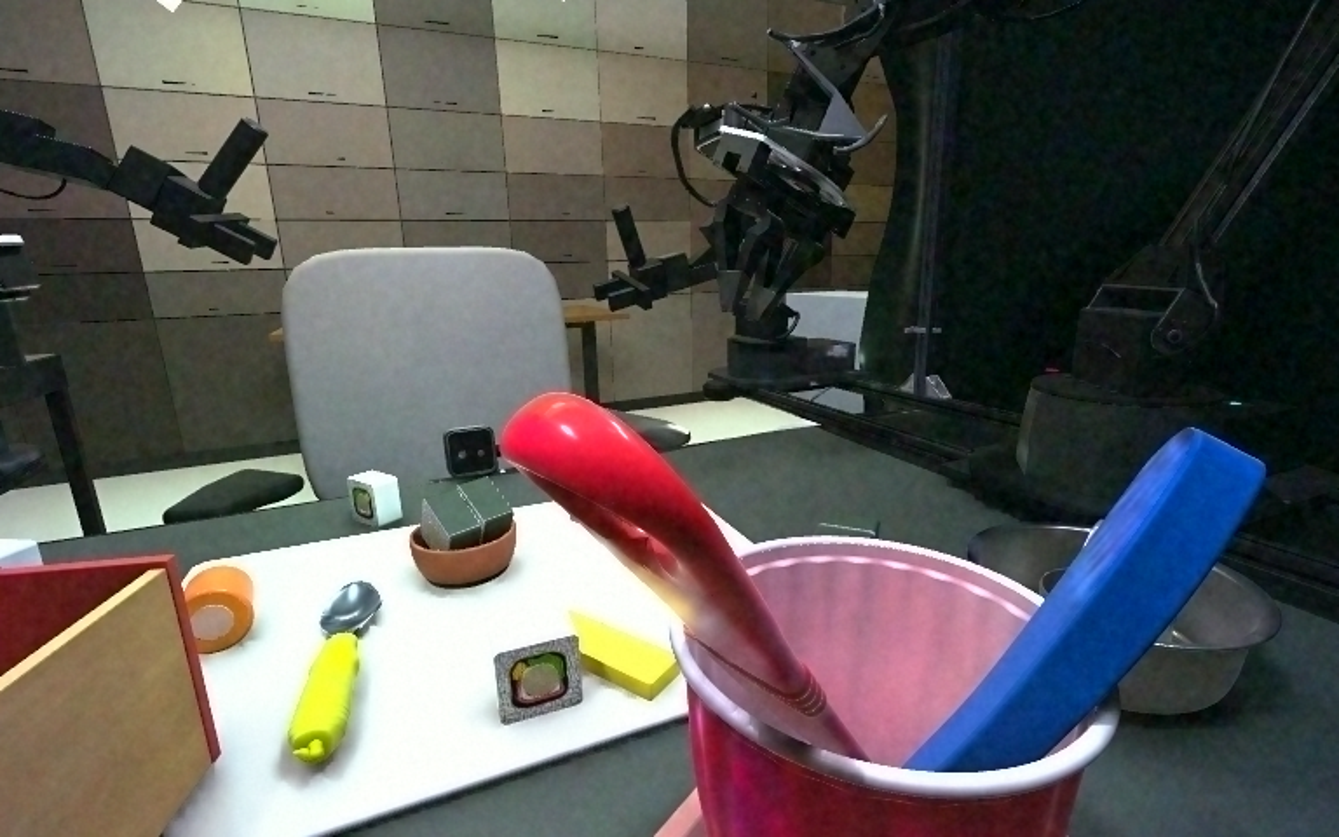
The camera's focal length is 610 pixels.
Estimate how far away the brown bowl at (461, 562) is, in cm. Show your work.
Physical size ≈ 6.0 cm
Opposite edges: (413, 559), (514, 551)
Size in the image = √((514 - 413)² + (559 - 551)²) = 101 px
Depth = focal length · physical size / size in the image = 610 · 6.0 / 101 = 36.2 cm
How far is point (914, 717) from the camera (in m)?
0.192
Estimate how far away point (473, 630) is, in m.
0.338
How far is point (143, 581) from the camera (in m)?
0.216
